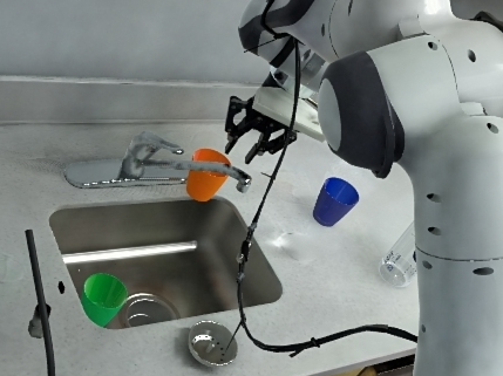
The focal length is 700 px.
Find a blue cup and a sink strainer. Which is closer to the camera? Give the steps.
Blue cup: pixel (337, 195), depth: about 142.7 cm
Sink strainer: pixel (204, 336), depth: about 111.9 cm
Comparison: 111.9 < 142.7
Answer: sink strainer
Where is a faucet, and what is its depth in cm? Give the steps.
Position in the image: (137, 176)
Endpoints: (125, 152), (127, 186)
Apparent size = sqrt((127 - 125)^2 + (186 - 152)^2) = 34 px
True size: about 6.1 cm
Distance = focal length * true size / apparent size = 700 * 6.1 / 34 = 125.6 cm
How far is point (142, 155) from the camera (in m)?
1.244
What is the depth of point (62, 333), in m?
1.032
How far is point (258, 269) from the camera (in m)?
1.332
